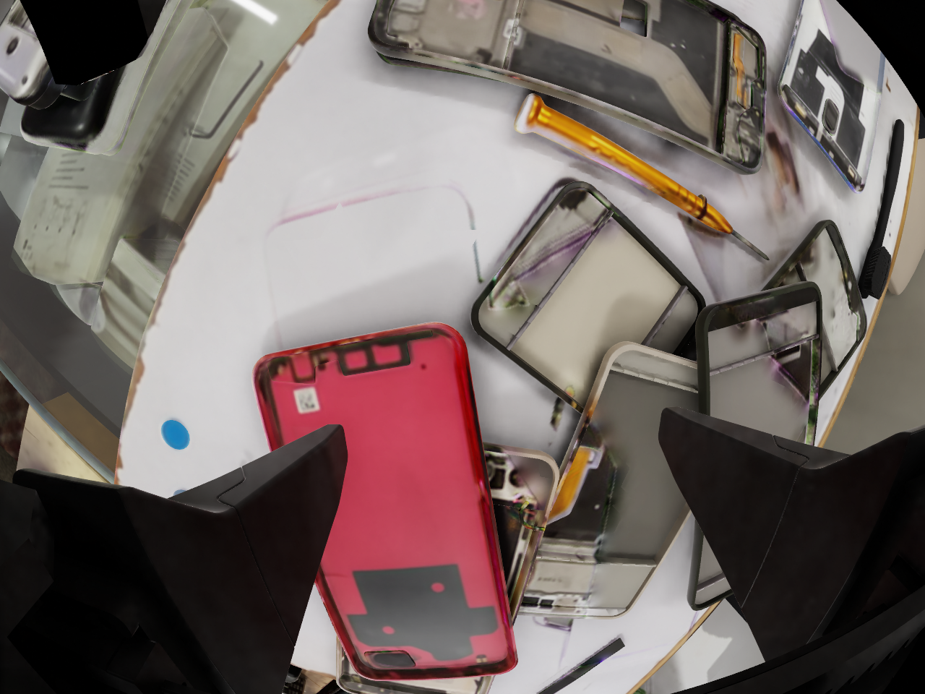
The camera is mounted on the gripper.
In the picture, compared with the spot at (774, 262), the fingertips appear lower.
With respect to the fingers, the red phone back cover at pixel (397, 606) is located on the left.
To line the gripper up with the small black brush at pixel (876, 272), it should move 210 mm to the right and 48 mm up.
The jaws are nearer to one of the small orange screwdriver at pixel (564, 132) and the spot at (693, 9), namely the small orange screwdriver at pixel (564, 132).
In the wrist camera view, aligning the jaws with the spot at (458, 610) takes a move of 13 mm to the left and 97 mm down.
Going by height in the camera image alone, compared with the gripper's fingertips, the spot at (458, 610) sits lower.
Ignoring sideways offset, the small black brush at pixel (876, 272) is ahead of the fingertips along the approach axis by 59 mm.
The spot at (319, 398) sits 71 mm from the gripper's fingertips.
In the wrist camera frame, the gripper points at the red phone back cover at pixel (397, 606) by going down.
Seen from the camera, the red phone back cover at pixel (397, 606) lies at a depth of 161 mm.
